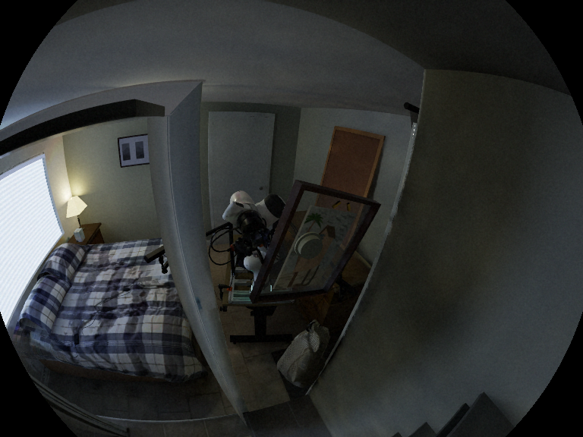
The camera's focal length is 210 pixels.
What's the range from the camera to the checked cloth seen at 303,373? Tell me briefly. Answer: The checked cloth seen at 303,373 sits about 848 mm away.
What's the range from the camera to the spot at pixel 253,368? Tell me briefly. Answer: The spot at pixel 253,368 sits about 1617 mm away.
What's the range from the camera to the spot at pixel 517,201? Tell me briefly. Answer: The spot at pixel 517,201 sits about 212 mm away.
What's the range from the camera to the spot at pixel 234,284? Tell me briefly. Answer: The spot at pixel 234,284 sits about 1618 mm away.
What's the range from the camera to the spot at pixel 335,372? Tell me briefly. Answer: The spot at pixel 335,372 sits about 817 mm away.
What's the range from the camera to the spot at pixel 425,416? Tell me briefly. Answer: The spot at pixel 425,416 sits about 333 mm away.
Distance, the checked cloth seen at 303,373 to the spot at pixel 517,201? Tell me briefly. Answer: approx 1074 mm
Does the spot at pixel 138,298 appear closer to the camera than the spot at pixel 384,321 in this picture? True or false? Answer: False
